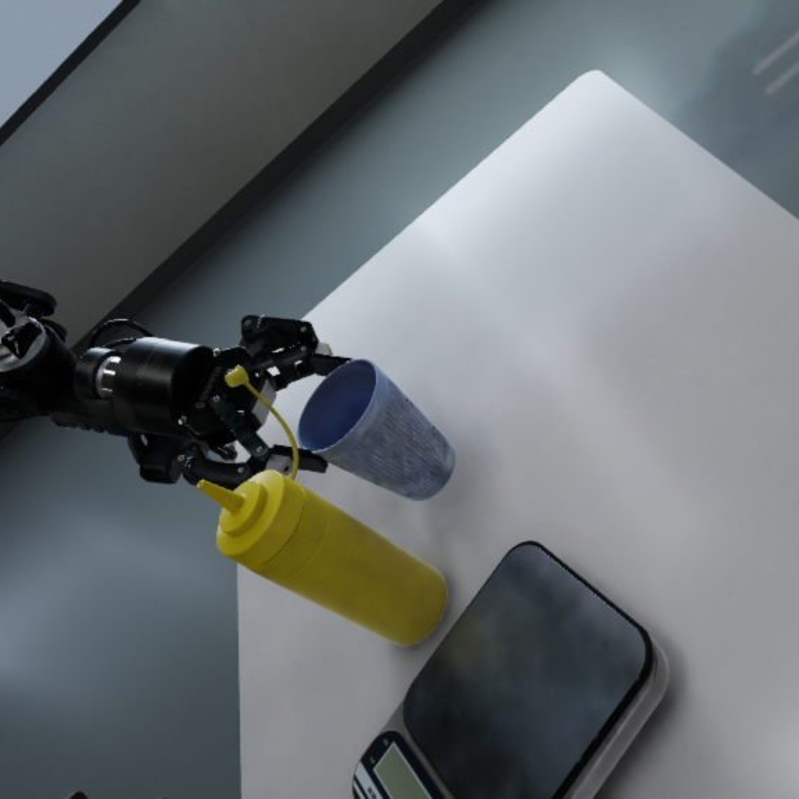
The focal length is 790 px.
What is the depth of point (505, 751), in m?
0.448
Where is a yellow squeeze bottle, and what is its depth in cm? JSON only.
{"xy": [400, 608], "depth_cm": 55.7}
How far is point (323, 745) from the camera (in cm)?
58.6
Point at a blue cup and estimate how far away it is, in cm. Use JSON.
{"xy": [379, 432], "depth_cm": 56.4}
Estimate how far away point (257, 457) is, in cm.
56.4
